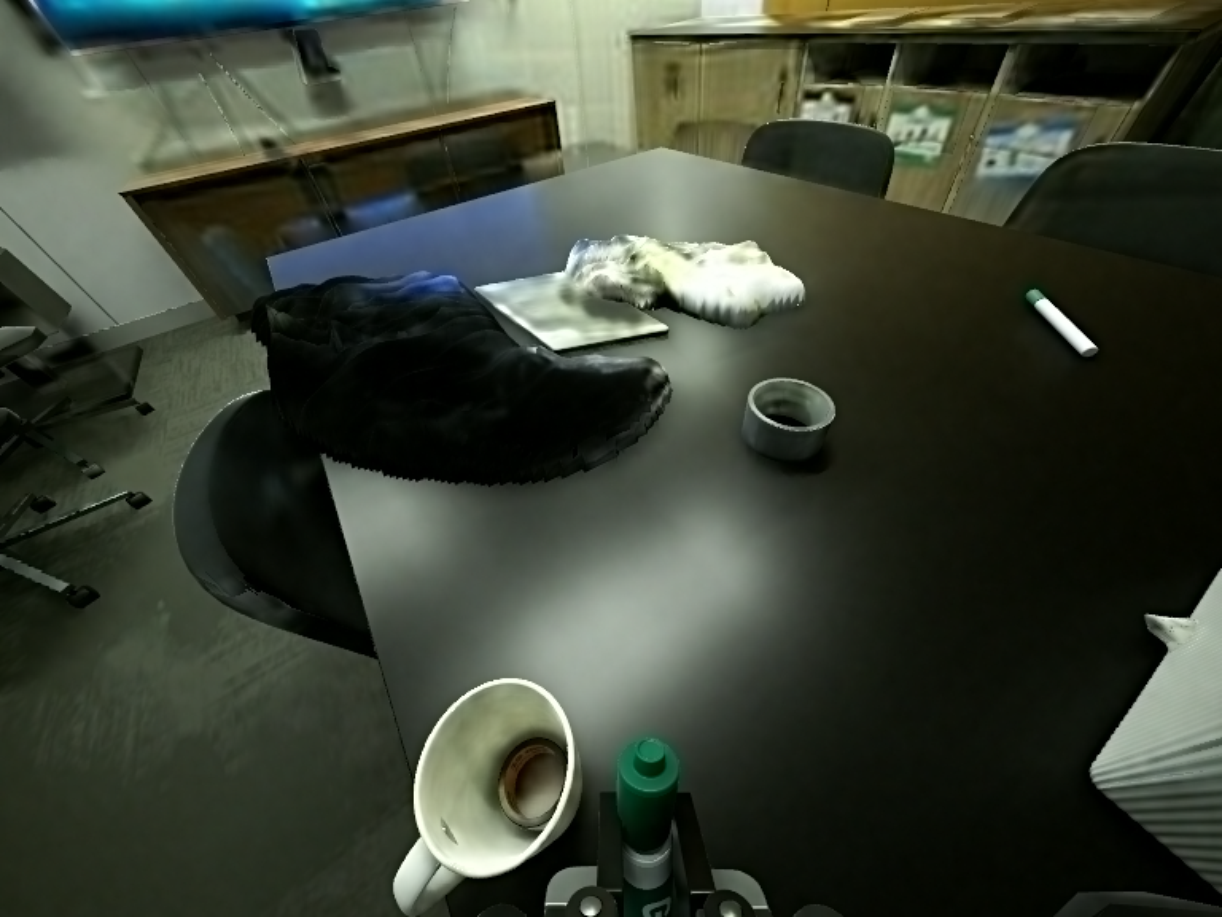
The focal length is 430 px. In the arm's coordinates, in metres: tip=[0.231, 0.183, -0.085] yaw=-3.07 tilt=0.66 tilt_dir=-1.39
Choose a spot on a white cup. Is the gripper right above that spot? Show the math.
White cup: pixel (452, 844)
Spot straight below the gripper: (645, 824)
Gap right in the image ≈ -0.097 m
Gap up in the image ≈ -0.003 m
Image right, in the arm's axes = (cos(yaw), sin(yaw)) = (cos(-3.07), sin(-3.07)) = (-0.997, -0.072)
Image up, in the arm's axes = (-sin(yaw), cos(yaw)) = (0.072, -0.997)
Move = gap right × image right + gap up × image up = -0.097 × (-0.997, -0.072) + (-0.003) × (0.072, -0.997) = (0.096, 0.010) m
Goal = tip + move = (0.231, 0.183) + (0.096, 0.010) = (0.327, 0.193) m
Length of the move = √(0.096² + 0.010²) = 0.097 m
Lined up (within 0.02 m)? 0.097 ≥ 0.02, so no
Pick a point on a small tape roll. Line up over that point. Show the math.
Small tape roll: pixel (511, 809)
Spot straight below the gripper: (645, 824)
Gap right in the image ≈ -0.086 m
Gap up in the image ≈ 0.014 m
Image right, in the arm's axes = (cos(yaw), sin(yaw)) = (cos(-3.07), sin(-3.07)) = (-0.997, -0.072)
Image up, in the arm's axes = (-sin(yaw), cos(yaw)) = (0.072, -0.997)
Move = gap right × image right + gap up × image up = -0.086 × (-0.997, -0.072) + 0.014 × (0.072, -0.997) = (0.087, -0.008) m
Goal = tip + move = (0.231, 0.183) + (0.087, -0.008) = (0.318, 0.175) m
Length of the move = √(0.087² + (-0.008)²) = 0.087 m
Already lined up (within 0.02 m)? 0.087 ≥ 0.02, so no
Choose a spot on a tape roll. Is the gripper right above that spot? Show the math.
Tape roll: pixel (778, 449)
Spot straight below the gripper: (645, 824)
Gap right in the image ≈ 0.157 m
Gap up in the image ≈ 0.319 m
Image right, in the arm's axes = (cos(yaw), sin(yaw)) = (cos(-3.07), sin(-3.07)) = (-0.997, -0.072)
Image up, in the arm's axes = (-sin(yaw), cos(yaw)) = (0.072, -0.997)
Move = gap right × image right + gap up × image up = 0.157 × (-0.997, -0.072) + 0.319 × (0.072, -0.997) = (-0.134, -0.329) m
Goal = tip + move = (0.231, 0.183) + (-0.134, -0.329) = (0.097, -0.146) m
Length of the move = √((-0.134)² + (-0.329)²) = 0.355 m
Lined up (within 0.02 m)? 0.355 ≥ 0.02, so no
